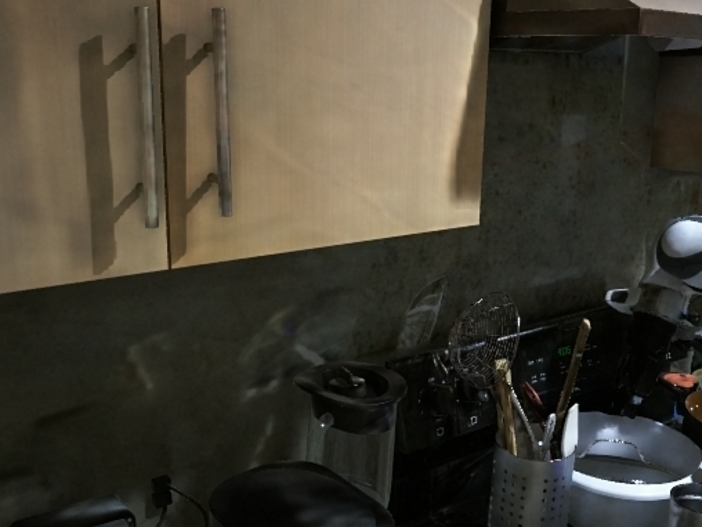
From the steel utensil holder at <532, 472>, how far is the blender jug lid at <364, 397>? Use a full sentence.
The Euclidean distance from the steel utensil holder at <532, 472> to the blender jug lid at <364, 397> measures 261 millimeters.
Say the depth of the surface at <661, 343>. Use a full sentence.
The surface at <661, 343> appears at a camera distance of 1247 millimeters.
How much distance separates the camera from the steel utensil holder at <532, 472>? Use a full sentence.
From the lens, the steel utensil holder at <532, 472> is about 1061 millimeters away.
is the surface at <636, 273> further away than 800 millimeters from cam
(Y/N)
Y
Is the surface at <259, 455> or is the steel tumbler at <699, 505> the farther one from the camera? Use a full sentence.
Between the surface at <259, 455> and the steel tumbler at <699, 505>, the more distant from the lens is the surface at <259, 455>.
